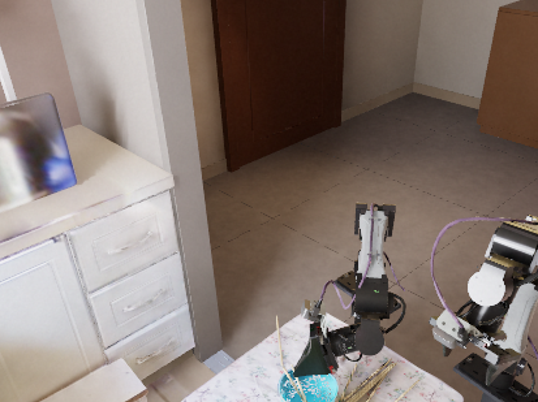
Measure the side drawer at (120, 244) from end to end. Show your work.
True span ≈ 31.1 cm
Opposite edges: (77, 263), (174, 222)
Apparent span = sqrt((174 - 77)^2 + (263 - 222)^2) = 105 px
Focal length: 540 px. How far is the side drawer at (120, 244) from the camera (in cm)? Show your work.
Depth = focal length * true span / apparent span = 540 * 31.1 / 105 = 159.9 cm
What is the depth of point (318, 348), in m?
1.112
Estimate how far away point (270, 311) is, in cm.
223.1
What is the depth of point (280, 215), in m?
2.857
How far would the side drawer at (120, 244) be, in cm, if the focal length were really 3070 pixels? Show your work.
Depth = focal length * true span / apparent span = 3070 * 31.1 / 105 = 909.3 cm
